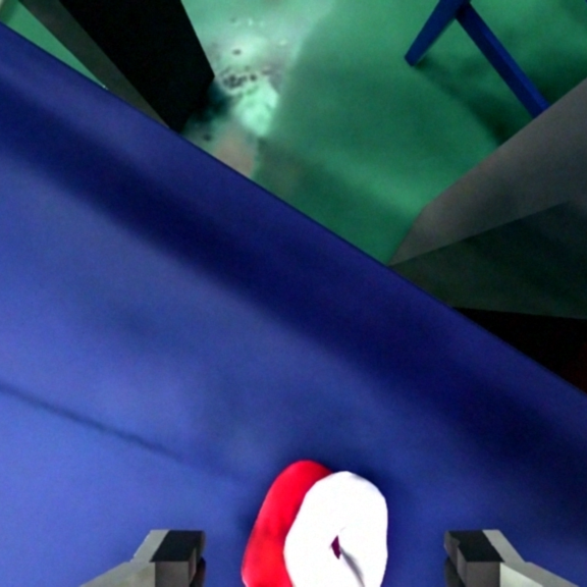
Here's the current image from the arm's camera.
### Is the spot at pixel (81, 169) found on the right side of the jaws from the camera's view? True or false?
False.

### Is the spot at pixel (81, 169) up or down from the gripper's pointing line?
Up.

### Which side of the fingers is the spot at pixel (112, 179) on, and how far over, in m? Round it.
Left by 0.07 m.

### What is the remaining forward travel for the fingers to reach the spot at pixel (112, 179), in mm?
20 mm.

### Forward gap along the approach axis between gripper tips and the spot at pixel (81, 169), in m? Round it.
0.02 m.

